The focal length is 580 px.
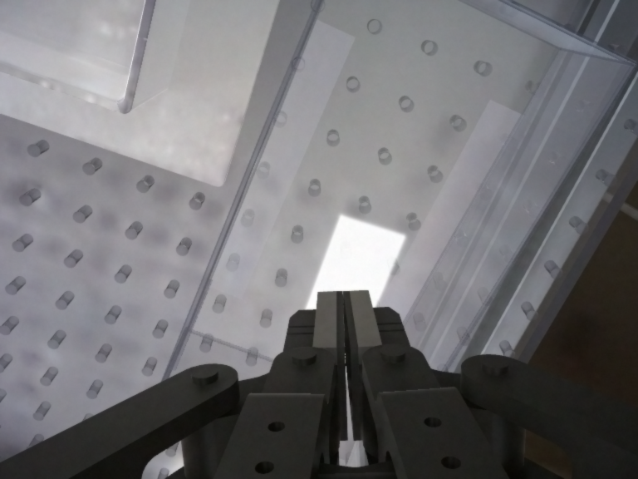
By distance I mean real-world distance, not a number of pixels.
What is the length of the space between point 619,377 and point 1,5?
1312 millimetres

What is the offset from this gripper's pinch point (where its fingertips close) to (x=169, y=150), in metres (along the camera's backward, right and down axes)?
(-0.104, -0.073, -0.064)

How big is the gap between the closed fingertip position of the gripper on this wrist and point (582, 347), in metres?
1.19

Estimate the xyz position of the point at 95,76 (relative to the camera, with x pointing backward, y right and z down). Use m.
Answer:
(-0.215, -0.083, -0.061)

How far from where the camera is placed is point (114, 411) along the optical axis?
97 mm

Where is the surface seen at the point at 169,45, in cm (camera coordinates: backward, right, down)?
(-21.9, -5.7, -7.4)

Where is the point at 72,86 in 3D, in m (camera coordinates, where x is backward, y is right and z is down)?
(-0.193, -0.083, -0.051)

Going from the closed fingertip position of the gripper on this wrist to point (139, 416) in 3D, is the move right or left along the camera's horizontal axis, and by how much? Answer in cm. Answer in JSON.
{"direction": "left", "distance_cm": 3.6}

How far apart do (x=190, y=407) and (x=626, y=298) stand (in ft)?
4.04

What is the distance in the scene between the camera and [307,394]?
0.296 feet

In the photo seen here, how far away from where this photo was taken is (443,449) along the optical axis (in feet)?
0.24

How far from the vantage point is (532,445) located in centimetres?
129.8

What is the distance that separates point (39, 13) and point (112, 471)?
0.683 ft

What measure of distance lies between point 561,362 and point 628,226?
0.32m

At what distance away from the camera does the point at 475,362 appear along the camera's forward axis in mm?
108

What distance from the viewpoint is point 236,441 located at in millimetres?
78

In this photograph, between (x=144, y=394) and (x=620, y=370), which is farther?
(x=620, y=370)

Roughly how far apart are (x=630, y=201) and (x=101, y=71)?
1.07 meters

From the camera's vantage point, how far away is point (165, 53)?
21.8cm

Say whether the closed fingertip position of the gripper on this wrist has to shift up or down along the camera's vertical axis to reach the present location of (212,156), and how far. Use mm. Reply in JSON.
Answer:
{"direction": "up", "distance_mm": 62}

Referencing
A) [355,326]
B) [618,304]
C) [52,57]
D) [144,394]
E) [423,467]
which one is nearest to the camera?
[423,467]

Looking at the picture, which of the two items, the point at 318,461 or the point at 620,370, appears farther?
the point at 620,370

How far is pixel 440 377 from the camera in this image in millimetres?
113

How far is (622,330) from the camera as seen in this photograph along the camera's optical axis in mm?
1178

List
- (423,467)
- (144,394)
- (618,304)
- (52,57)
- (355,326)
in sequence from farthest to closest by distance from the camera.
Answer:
(618,304) → (52,57) → (355,326) → (144,394) → (423,467)

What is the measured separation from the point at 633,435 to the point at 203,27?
0.21m

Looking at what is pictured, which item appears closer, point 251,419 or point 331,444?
point 251,419
